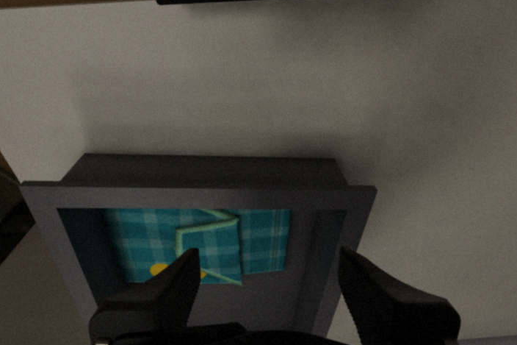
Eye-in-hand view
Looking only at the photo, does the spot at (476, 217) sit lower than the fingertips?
No.
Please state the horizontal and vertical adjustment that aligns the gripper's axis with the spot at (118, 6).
Jog 4.7 in to the left and 6.4 in up.
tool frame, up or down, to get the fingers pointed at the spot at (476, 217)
To aim directly at the spot at (476, 217), the end effector must shift, in its own frame, down.
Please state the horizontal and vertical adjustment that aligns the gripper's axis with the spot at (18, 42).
Jog 8.1 in to the left and 5.3 in up.
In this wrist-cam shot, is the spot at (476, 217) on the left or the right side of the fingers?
Right, judging by the image.
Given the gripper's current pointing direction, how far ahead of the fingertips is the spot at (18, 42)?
The spot at (18, 42): 4.5 in.
